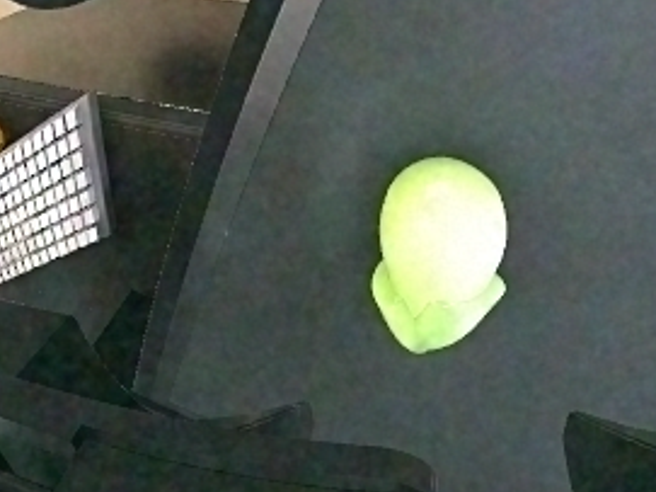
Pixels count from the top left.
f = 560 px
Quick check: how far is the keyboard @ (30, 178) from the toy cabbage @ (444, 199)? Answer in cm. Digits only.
54.0
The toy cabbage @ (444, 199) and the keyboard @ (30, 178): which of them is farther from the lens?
keyboard
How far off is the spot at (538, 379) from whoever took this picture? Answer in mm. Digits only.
268
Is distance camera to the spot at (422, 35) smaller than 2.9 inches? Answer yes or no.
No.
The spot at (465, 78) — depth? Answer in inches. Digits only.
7.3
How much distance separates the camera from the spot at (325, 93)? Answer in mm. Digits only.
198
